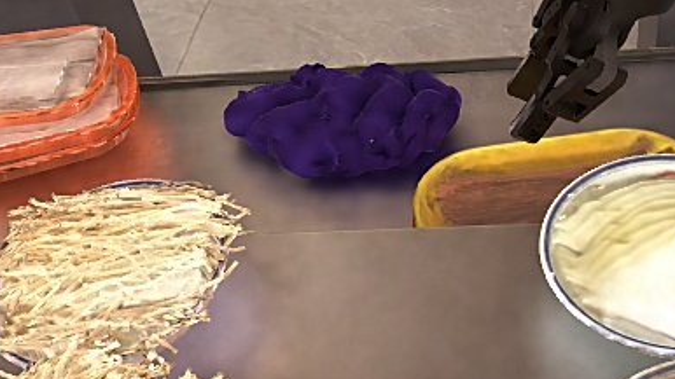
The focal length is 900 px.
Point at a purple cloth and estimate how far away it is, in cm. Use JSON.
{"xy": [369, 131], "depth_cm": 71.1}
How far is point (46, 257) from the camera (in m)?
0.496
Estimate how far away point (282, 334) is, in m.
0.500
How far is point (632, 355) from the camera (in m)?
0.463
